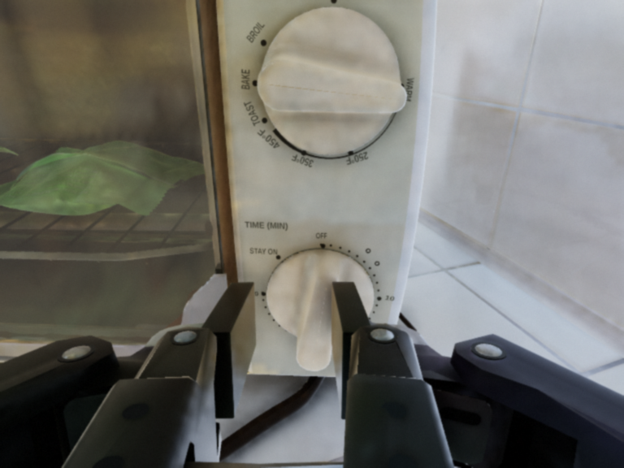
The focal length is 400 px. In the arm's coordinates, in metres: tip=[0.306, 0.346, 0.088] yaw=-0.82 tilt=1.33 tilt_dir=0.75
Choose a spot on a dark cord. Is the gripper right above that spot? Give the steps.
Dark cord: at (297, 397)
Where the gripper would land: (296, 465)
Offset right in the image ≈ 0.000 m
Offset up in the image ≈ 0.026 m
Image right, in the arm's axes = (cos(yaw), sin(yaw)) = (cos(-0.82), sin(-0.82)) = (0.682, -0.731)
Image up, in the arm's axes = (-sin(yaw), cos(yaw)) = (0.731, 0.682)
Move = offset right × image right + offset up × image up = 0.000 × (0.682, -0.731) + 0.026 × (0.731, 0.682) = (0.019, 0.018) m
New position = tip + move = (0.306, 0.346) + (0.019, 0.018) = (0.325, 0.364) m
Length of the move = √(0.019² + 0.018²) = 0.026 m
Lined up (within 0.02 m)? 0.026 ≥ 0.02, so no
